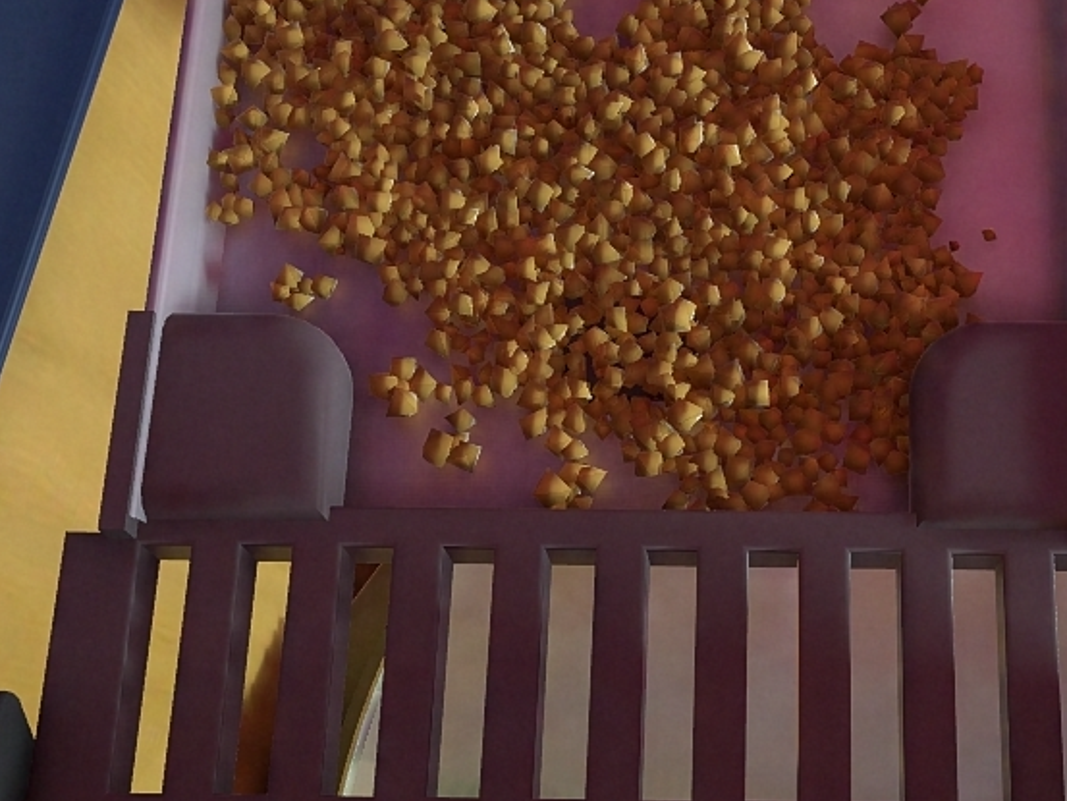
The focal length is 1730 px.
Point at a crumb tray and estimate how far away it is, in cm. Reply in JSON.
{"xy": [218, 383], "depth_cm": 10.6}
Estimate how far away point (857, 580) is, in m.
0.26
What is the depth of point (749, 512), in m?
0.10
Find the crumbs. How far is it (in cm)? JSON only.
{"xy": [828, 315], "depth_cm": 10.8}
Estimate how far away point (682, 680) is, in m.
0.24
